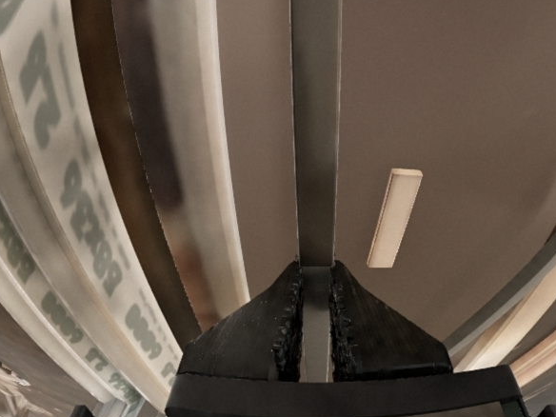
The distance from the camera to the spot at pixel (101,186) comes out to 7.5 inches.
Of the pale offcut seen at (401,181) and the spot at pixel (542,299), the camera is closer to the pale offcut seen at (401,181).
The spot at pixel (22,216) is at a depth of 6.5 inches.
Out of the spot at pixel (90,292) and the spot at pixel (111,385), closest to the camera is the spot at pixel (90,292).
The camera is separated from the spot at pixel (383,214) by 8.1 inches.
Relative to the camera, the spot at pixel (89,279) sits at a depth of 7.8 inches.
